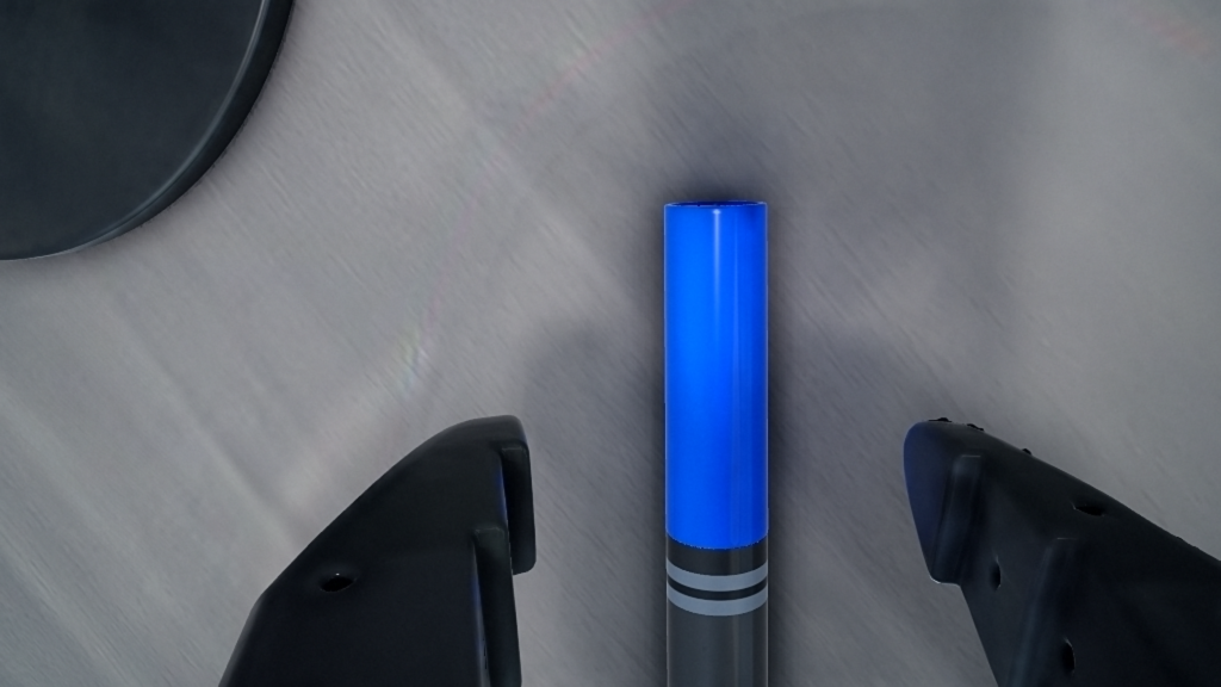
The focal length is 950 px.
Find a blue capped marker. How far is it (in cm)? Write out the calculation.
Pixel: (736, 624)
Edges: (666, 609), (767, 609)
Size in pixels = 767 − 666 = 101 px
True size ≈ 1.4 cm
Distance = focal length × true size ÷ size in pixels = 950 × 1.4 ÷ 101 = 13.2 cm
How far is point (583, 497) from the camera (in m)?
0.146
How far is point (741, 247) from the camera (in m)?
0.119
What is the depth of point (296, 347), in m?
0.153
